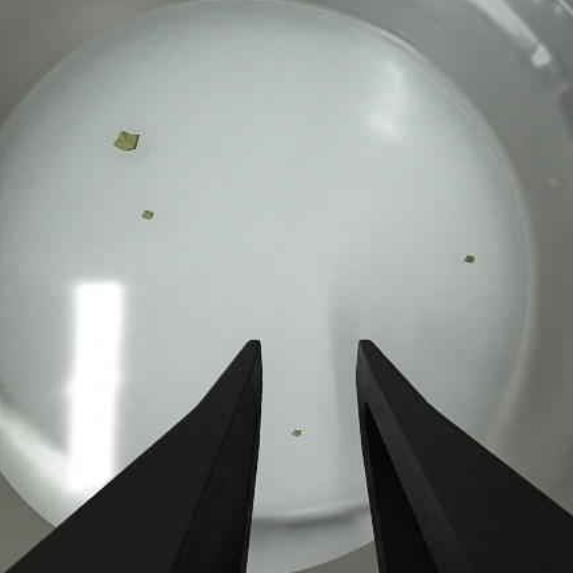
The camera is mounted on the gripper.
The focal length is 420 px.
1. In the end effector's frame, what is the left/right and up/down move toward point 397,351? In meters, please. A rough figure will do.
right 0.03 m, down 0.03 m
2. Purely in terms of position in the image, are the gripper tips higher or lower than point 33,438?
higher
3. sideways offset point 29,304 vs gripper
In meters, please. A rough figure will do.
left 0.10 m
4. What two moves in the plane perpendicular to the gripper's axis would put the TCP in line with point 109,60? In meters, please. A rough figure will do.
left 0.08 m, up 0.06 m
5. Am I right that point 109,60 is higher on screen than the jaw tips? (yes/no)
yes
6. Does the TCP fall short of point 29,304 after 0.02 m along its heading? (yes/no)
yes
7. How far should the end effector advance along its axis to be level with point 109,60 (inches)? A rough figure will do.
4 in
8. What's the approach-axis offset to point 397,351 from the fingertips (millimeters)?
36 mm
